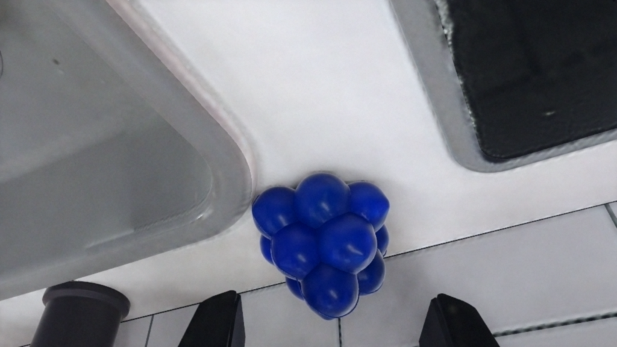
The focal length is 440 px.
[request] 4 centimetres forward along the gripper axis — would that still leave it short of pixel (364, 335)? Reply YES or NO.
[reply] NO
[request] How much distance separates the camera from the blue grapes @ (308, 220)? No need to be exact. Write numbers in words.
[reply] thirteen centimetres
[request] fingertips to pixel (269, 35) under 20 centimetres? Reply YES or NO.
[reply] YES
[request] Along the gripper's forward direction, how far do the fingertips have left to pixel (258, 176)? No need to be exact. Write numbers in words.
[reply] three centimetres
